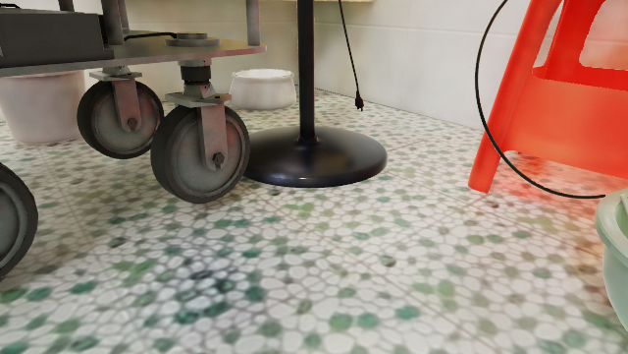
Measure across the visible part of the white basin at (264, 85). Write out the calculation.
True size ≈ 24.0 cm
Edges: (229, 89), (295, 89)
Size in pixels = 295 - 229 = 66 px
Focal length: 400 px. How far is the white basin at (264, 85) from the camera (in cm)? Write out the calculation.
Distance = focal length × true size / size in pixels = 400 × 24.0 / 66 = 145.5 cm
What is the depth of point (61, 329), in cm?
46.4
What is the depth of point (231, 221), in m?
0.700
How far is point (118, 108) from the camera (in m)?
0.837
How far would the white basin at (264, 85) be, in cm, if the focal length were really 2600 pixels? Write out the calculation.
Distance = focal length × true size / size in pixels = 2600 × 24.0 / 66 = 945.5 cm
